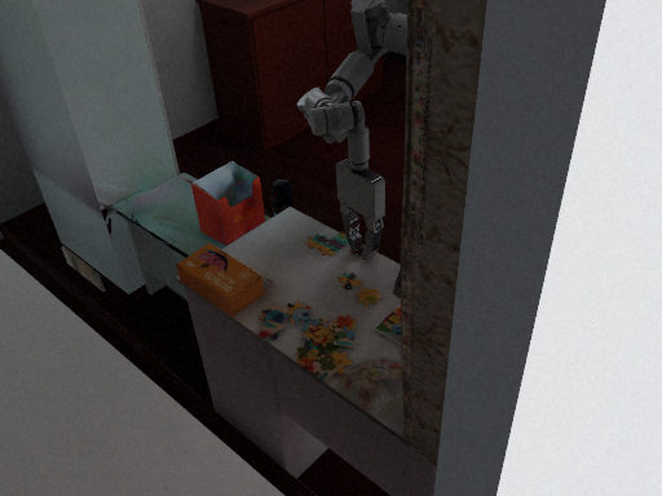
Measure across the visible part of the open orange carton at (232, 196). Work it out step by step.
Actual size ~ 25.6 cm
Edge pixels: (196, 211), (261, 185)
Size in the image = sqrt((261 - 196)**2 + (211 - 185)**2) = 70 px
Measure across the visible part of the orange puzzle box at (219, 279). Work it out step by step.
Actual size ~ 13.8 cm
Edge pixels: (205, 299), (234, 258)
Size in the image = sqrt((234 - 205)**2 + (299 - 258)**2) = 50 px
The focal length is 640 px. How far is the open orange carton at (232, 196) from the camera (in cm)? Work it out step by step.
Distance = focal length * actual size / size in the image = 640 * 25.6 / 70 = 234.1 cm
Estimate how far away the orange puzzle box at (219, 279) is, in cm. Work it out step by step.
Distance = focal length * actual size / size in the image = 640 * 13.8 / 50 = 176.6 cm
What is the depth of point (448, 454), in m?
1.186
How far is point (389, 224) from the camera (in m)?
3.193
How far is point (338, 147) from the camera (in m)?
3.794
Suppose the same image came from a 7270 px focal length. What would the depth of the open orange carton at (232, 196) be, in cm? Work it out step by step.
Distance = focal length * actual size / size in the image = 7270 * 25.6 / 70 = 2658.7 cm
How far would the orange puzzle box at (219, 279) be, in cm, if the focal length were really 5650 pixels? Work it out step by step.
Distance = focal length * actual size / size in the image = 5650 * 13.8 / 50 = 1559.4 cm
